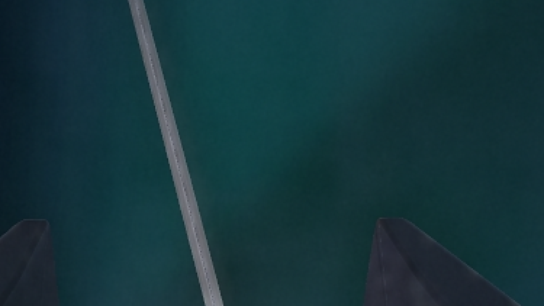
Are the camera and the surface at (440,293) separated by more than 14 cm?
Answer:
No.
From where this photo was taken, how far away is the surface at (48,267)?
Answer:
9.3 cm.
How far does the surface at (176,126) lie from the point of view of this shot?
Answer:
10.3 cm.
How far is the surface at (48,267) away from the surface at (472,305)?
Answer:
4.3 cm.
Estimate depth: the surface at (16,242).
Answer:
8.5 cm.
